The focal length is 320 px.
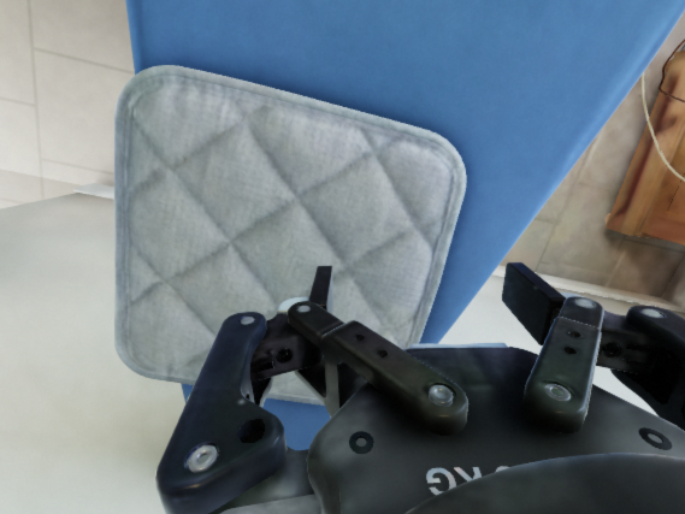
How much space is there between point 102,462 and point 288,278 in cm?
27.8

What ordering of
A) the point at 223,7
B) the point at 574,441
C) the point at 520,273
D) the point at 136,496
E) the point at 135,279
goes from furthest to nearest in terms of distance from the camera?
the point at 136,496, the point at 135,279, the point at 223,7, the point at 520,273, the point at 574,441

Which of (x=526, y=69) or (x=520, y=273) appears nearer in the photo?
(x=520, y=273)

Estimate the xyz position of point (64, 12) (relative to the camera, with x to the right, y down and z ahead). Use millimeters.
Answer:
(-782, -694, 906)

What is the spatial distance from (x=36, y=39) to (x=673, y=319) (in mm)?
1441

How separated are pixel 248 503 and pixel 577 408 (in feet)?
0.227

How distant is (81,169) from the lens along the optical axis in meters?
1.059

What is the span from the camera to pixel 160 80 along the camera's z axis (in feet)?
0.563

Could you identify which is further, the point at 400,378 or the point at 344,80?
the point at 344,80

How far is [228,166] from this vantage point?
0.184 metres

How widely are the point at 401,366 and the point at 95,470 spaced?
0.369m

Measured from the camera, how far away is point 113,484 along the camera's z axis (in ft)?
0.980

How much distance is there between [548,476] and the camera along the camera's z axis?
0.116ft

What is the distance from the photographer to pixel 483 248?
214 mm

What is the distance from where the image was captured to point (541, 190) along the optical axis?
20.1cm

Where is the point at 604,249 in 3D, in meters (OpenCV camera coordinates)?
(1.043, -0.031, 1.207)

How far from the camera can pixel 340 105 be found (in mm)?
185

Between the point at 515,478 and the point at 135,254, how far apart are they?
23.1cm

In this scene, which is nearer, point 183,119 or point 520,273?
point 520,273

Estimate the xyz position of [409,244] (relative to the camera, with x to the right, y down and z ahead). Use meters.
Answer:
(0.044, -0.008, 0.201)

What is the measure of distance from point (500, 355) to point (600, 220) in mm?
1439

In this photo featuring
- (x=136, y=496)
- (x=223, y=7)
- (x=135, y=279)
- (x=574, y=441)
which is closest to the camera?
(x=574, y=441)

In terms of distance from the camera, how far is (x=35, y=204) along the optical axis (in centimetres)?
84.9
